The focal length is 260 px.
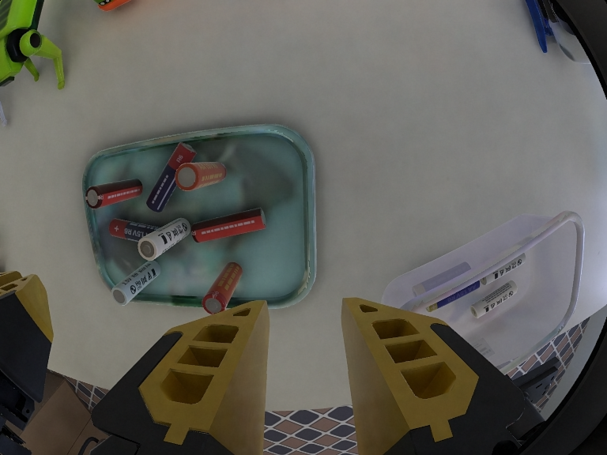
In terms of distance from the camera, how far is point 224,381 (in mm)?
46

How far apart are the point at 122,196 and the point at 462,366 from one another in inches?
7.25

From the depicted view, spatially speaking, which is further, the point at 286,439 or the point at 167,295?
the point at 286,439

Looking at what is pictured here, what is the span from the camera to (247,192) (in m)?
0.164

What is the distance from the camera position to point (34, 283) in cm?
8.8

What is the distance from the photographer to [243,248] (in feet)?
0.568

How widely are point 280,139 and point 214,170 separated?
4.6 cm

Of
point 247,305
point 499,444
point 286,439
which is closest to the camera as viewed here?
point 499,444

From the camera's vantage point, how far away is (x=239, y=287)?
0.181 m

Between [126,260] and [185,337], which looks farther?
[126,260]

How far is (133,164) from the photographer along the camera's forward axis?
0.515 feet

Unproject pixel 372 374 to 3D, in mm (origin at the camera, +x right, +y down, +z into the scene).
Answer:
(16, 35, 54)

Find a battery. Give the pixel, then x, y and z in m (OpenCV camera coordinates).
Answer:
(221, 291), at (-0.045, 0.035, 0.135)

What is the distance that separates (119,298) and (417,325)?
161mm

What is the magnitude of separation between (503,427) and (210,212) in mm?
177

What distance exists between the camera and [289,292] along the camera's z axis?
182mm

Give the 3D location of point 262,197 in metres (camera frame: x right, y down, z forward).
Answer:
(-0.026, -0.019, 0.165)

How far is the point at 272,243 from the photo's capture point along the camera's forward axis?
0.566ft
